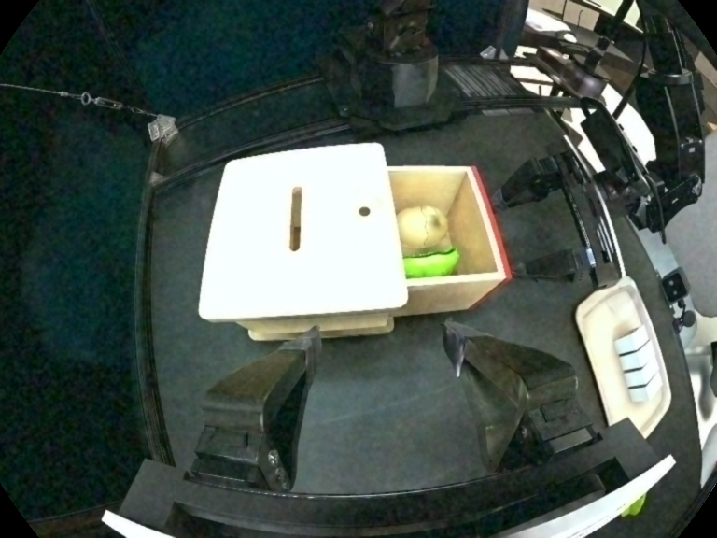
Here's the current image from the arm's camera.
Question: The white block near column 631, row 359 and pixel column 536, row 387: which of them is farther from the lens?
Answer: The white block near column 631, row 359.

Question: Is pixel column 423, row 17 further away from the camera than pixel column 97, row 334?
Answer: Yep.

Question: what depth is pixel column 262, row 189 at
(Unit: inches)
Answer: ~8.9 inches.

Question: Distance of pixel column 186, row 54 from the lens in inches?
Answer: ~13.2 inches.

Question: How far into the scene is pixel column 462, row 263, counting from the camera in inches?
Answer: ~10.9 inches.

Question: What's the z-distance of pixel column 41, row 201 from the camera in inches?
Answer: ~6.1 inches.

